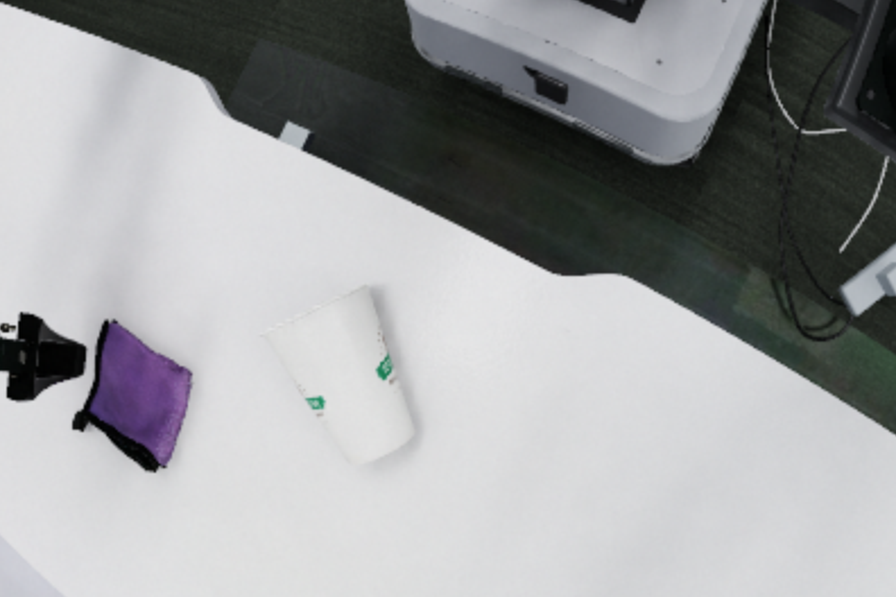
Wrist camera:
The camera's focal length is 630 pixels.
[INFO] depth to the purple rag (cm): 54.0
[INFO] estimated width of the white paper cup at pixel (338, 353) (cm): 6.8
[INFO] real length of the white paper cup at pixel (338, 353) (cm): 11.7
